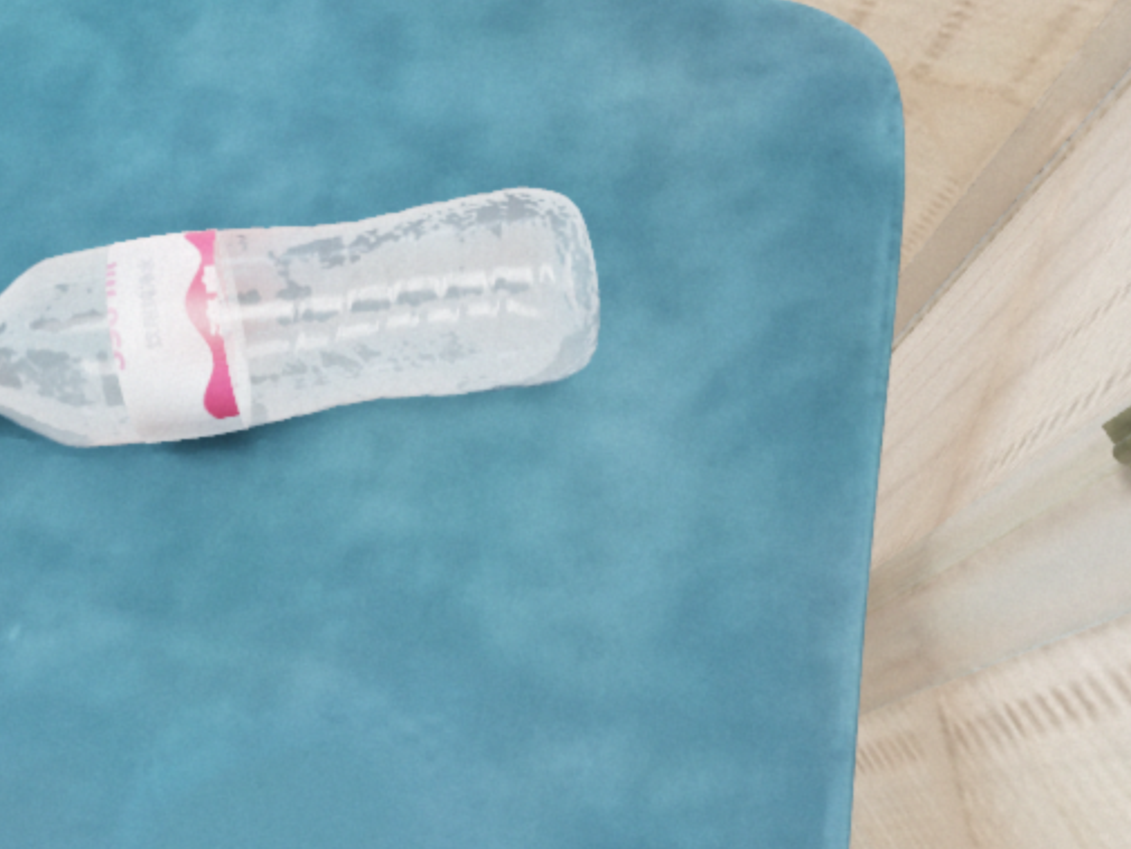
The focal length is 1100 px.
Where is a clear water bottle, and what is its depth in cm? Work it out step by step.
Pixel: (453, 285)
Endpoints: (267, 228), (293, 416)
Size in pixels = √((293 - 267)² + (416 - 228)²) = 190 px
Actual size ≈ 6.1 cm
Distance from the camera = focal length · actual size / size in pixels = 1100 · 6.1 / 190 = 35.3 cm
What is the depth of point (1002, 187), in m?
0.860
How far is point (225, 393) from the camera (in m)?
0.346
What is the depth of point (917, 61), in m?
0.829
